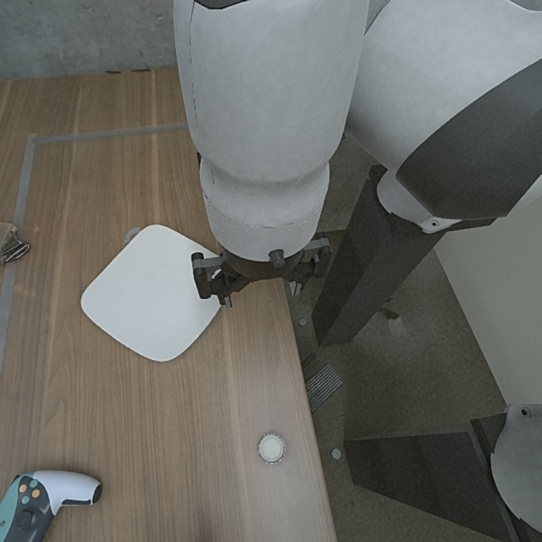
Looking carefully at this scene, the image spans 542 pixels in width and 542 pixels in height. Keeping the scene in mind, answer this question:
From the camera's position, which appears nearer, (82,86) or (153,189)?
(153,189)

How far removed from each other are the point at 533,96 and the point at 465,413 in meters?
1.513

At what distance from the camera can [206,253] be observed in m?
0.622

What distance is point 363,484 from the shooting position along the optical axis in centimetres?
110.4

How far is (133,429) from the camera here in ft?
1.653

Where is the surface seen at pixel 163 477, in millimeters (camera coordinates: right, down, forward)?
(-149, 286, 478)

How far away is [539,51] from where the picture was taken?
0.472 feet

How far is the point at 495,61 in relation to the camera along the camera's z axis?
0.149 meters

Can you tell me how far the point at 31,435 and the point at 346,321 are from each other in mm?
914

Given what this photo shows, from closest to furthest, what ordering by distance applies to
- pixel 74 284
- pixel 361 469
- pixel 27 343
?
pixel 27 343, pixel 74 284, pixel 361 469

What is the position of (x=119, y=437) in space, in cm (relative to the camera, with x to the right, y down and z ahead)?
(-21.9, 24.1, 49.9)

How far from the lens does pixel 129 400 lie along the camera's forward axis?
52.1 cm

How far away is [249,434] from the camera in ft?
1.660

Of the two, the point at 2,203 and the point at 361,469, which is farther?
the point at 361,469

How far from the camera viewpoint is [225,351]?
0.561 metres

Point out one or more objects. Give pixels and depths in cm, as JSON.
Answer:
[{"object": "round lid", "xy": [271, 454], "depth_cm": 49.4}, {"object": "rectangular block", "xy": [6, 241], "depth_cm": 62.1}, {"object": "white square plate", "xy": [145, 281], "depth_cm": 60.6}]

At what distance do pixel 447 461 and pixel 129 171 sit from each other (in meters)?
0.816

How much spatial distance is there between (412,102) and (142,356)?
1.707ft
